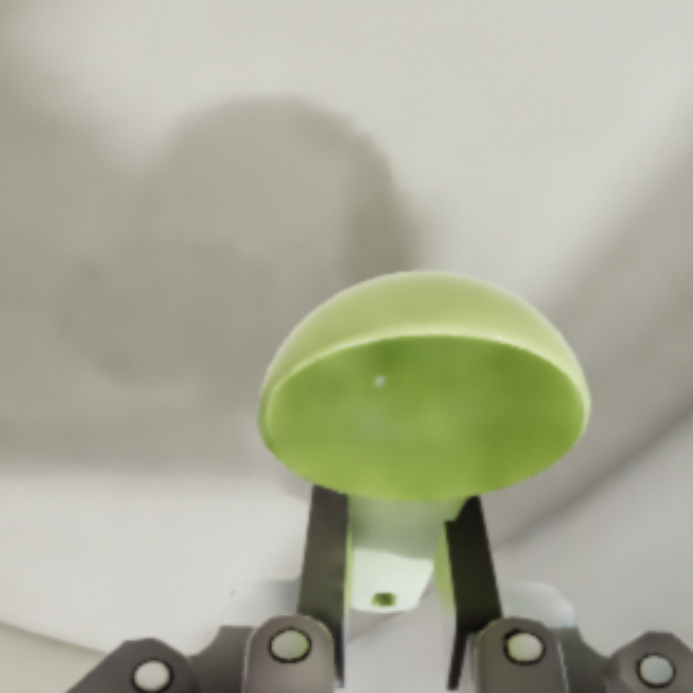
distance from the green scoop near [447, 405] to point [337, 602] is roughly 3 cm
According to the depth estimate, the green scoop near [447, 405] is 10 cm from the camera.
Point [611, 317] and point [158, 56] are 10 cm apart.
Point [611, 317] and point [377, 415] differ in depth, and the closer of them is point [377, 415].
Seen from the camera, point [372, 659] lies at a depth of 25 cm.
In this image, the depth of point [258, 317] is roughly 13 cm.
